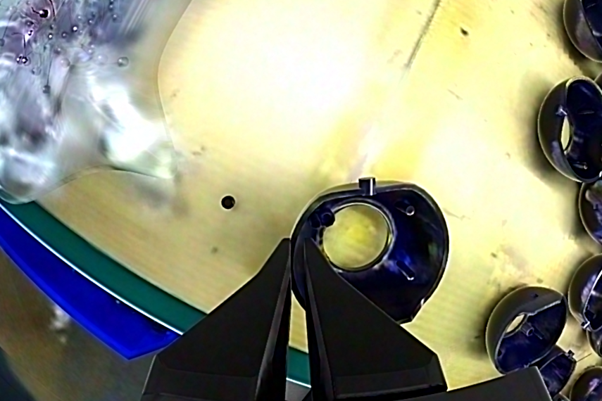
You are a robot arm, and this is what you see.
The in-plane displacement between the gripper axis and the dark blue shell located at (x=593, y=117) amounts to 0.206 metres to the right and 0.056 metres up.
The along-axis distance from the fingertips to the dark blue shell located at (x=593, y=117) works out to 0.052 metres.
